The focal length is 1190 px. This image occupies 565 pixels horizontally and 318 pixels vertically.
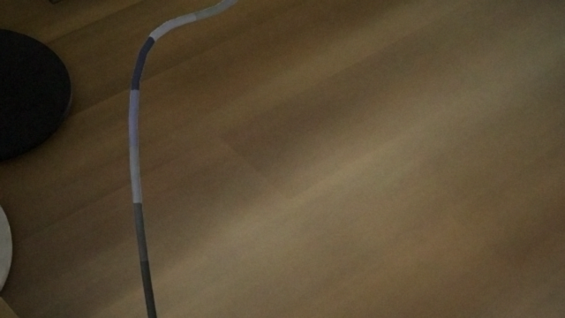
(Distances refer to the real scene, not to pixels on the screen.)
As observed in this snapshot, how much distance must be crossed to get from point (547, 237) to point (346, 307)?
0.37 m

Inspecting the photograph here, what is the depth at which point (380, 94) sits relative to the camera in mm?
2109

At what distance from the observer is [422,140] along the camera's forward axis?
203.4 centimetres

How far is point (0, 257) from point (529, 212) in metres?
0.84

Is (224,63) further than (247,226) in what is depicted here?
Yes

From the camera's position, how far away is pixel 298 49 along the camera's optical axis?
2175 mm

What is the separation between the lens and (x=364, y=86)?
6.954 ft

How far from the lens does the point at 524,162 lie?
202.0 centimetres

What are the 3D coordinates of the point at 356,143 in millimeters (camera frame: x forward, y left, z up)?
(2016, -125, 26)

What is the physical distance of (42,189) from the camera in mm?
1882

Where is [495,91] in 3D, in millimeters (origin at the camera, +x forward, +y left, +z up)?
(2140, -382, 121)

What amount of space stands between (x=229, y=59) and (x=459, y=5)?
19.05 inches

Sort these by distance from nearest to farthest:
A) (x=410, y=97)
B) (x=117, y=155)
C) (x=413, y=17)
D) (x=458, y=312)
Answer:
(x=458, y=312)
(x=117, y=155)
(x=410, y=97)
(x=413, y=17)

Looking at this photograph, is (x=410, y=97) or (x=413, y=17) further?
(x=413, y=17)

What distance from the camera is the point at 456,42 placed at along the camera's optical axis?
7.306ft

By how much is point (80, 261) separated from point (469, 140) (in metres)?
0.70

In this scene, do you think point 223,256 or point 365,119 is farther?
point 365,119

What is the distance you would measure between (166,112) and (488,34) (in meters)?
0.65

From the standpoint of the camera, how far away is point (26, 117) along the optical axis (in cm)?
194.7

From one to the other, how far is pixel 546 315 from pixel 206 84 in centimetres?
70.9

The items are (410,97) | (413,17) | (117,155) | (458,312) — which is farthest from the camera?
(413,17)

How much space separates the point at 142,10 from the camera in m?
2.21

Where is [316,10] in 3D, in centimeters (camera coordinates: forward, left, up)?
(225.9, -6.4, 28.2)
